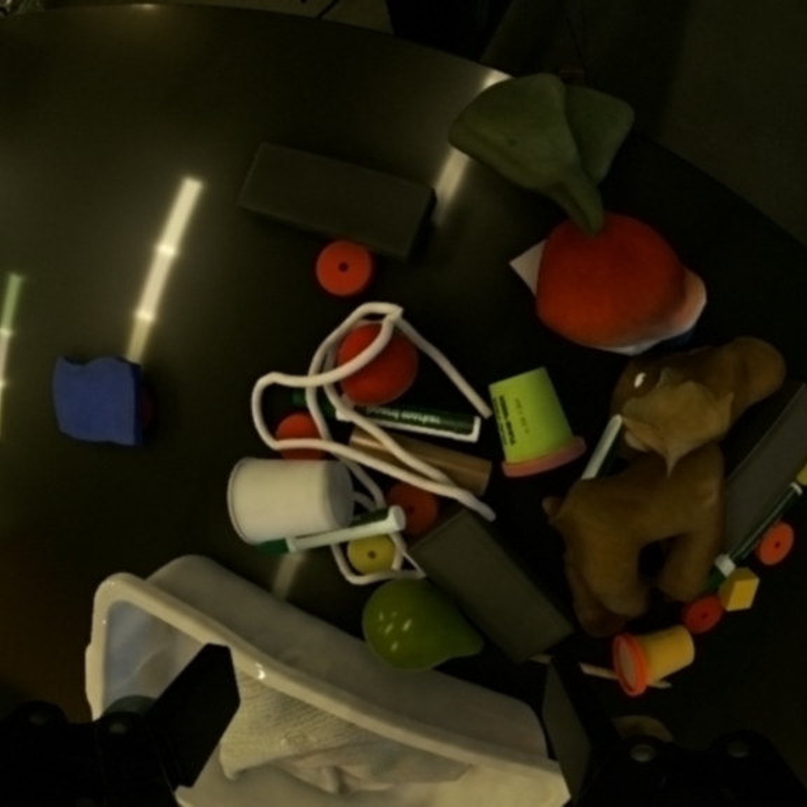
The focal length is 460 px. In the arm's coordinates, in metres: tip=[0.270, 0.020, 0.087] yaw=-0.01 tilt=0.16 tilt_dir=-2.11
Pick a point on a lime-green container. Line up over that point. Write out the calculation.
Lime-green container: at (520, 405)
Where the gripper would land: (430, 488)
Offset right in the image ≈ 0.050 m
Offset up in the image ≈ 0.051 m
Image right, in the arm's axes = (cos(yaw), sin(yaw)) = (cos(-0.01), sin(-0.01)) = (1.000, -0.010)
Image up, in the arm's axes = (-sin(yaw), cos(yaw)) = (0.010, 1.000)
Move = offset right × image right + offset up × image up = 0.050 × (1.000, -0.010) + 0.051 × (0.010, 1.000) = (0.051, 0.050) m
Goal = tip + move = (0.270, 0.020) + (0.051, 0.050) = (0.321, 0.070) m
Distance to move = √(0.051² + 0.050²) = 0.071 m
Lined up before moving (within 0.02 m)? 0.071 ≥ 0.02, so no
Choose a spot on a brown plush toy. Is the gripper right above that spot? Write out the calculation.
Brown plush toy: at (680, 453)
Where the gripper would land: (430, 488)
Offset right in the image ≈ 0.141 m
Offset up in the image ≈ 0.029 m
Image right, in the arm's axes = (cos(yaw), sin(yaw)) = (cos(-0.01), sin(-0.01)) = (1.000, -0.010)
Image up, in the arm's axes = (-sin(yaw), cos(yaw)) = (0.010, 1.000)
Move = offset right × image right + offset up × image up = 0.141 × (1.000, -0.010) + 0.029 × (0.010, 1.000) = (0.141, 0.028) m
Goal = tip + move = (0.270, 0.020) + (0.141, 0.028) = (0.411, 0.048) m
Distance to move = √(0.141² + 0.028²) = 0.144 m
Lined up (within 0.02 m)? 0.144 ≥ 0.02, so no
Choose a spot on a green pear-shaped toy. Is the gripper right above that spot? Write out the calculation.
Green pear-shaped toy: at (405, 633)
Where the gripper would land: (430, 488)
Offset right in the image ≈ -0.013 m
Offset up in the image ≈ -0.090 m
Image right, in the arm's axes = (cos(yaw), sin(yaw)) = (cos(-0.01), sin(-0.01)) = (1.000, -0.010)
Image up, in the arm's axes = (-sin(yaw), cos(yaw)) = (0.010, 1.000)
Move = offset right × image right + offset up × image up = -0.013 × (1.000, -0.010) + (-0.090) × (0.010, 1.000) = (-0.014, -0.090) m
Goal = tip + move = (0.270, 0.020) + (-0.014, -0.090) = (0.256, -0.070) m
Distance to move = √((-0.014)² + (-0.090)²) = 0.091 m
Lined up (within 0.02 m)? 0.091 ≥ 0.02, so no
